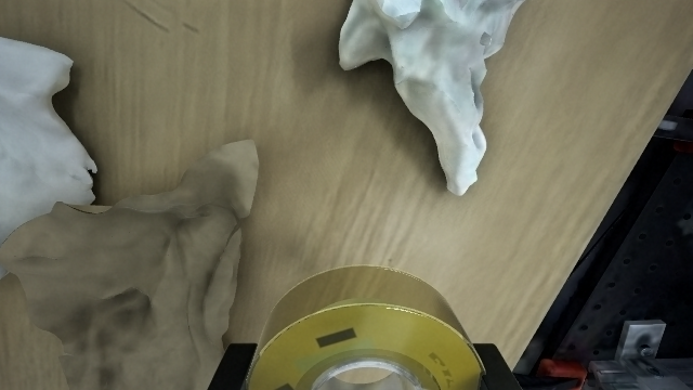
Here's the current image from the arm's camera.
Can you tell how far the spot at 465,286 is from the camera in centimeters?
About 16.4 centimeters.
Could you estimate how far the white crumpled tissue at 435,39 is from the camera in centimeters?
About 9.1 centimeters.
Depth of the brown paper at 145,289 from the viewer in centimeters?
About 14.8 centimeters.
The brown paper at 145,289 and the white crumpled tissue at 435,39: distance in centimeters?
About 17.5 centimeters.
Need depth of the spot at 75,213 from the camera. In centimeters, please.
About 10.9 centimeters.
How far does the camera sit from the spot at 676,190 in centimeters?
About 23.4 centimeters.
